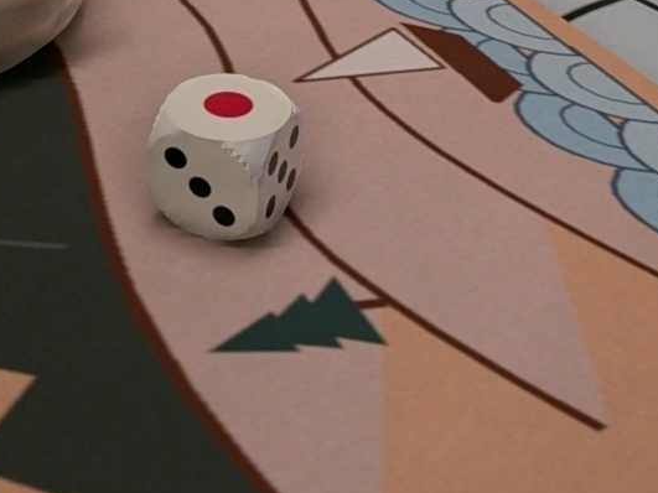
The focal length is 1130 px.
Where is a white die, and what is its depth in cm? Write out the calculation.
Pixel: (218, 146)
Endpoints: (199, 233), (248, 76)
Size in the image = sqrt((248 - 199)**2 + (233 - 76)**2) = 164 px
True size ~ 2.3 cm
Depth = focal length * true size / size in the image = 1130 * 2.3 / 164 = 15.8 cm
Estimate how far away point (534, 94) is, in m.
0.195
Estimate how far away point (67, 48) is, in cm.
19.5
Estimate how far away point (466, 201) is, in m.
0.168
